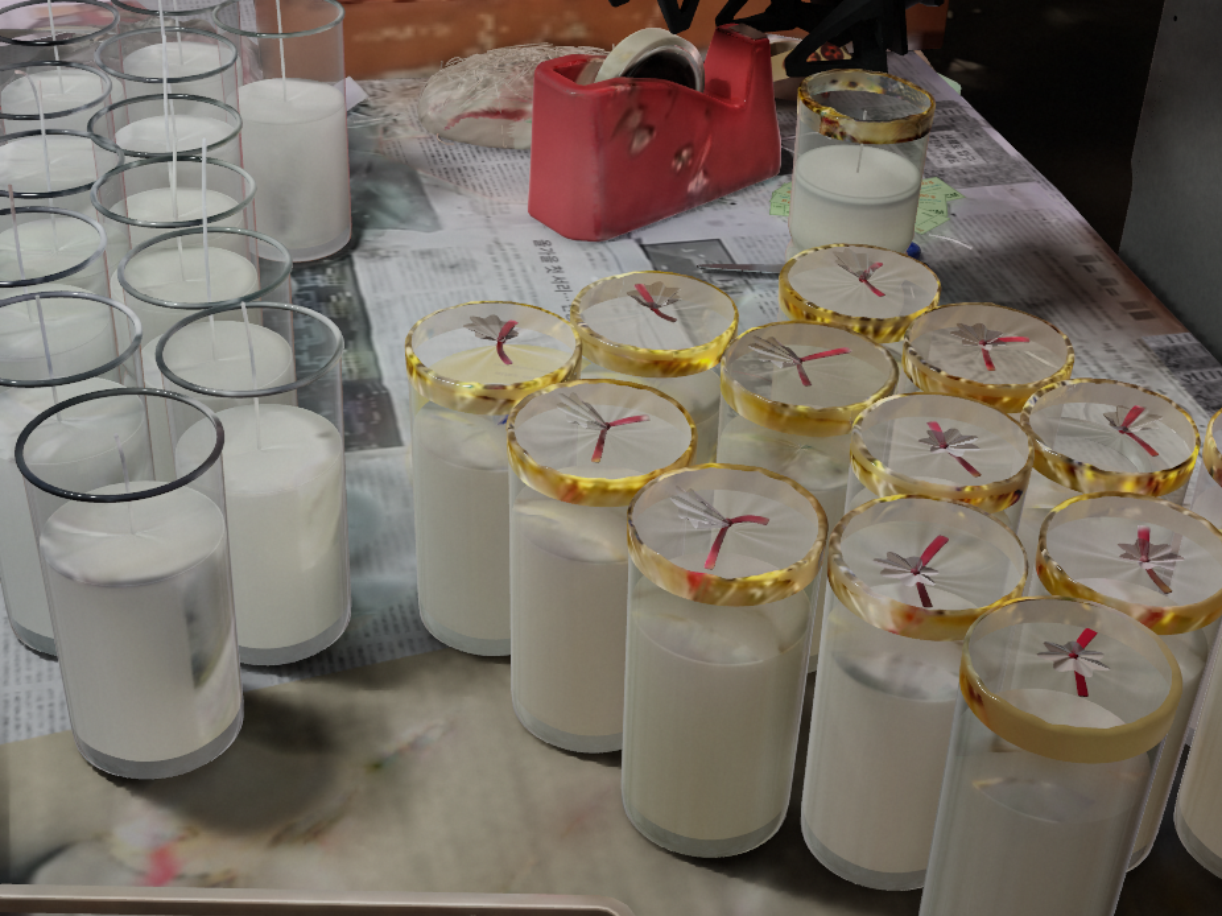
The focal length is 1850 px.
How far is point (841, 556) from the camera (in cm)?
71.4
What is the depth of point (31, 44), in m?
1.08
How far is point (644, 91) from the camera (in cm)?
121.9
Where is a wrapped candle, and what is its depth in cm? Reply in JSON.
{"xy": [692, 661], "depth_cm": 72.3}
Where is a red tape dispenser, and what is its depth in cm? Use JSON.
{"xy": [579, 147], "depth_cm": 121.3}
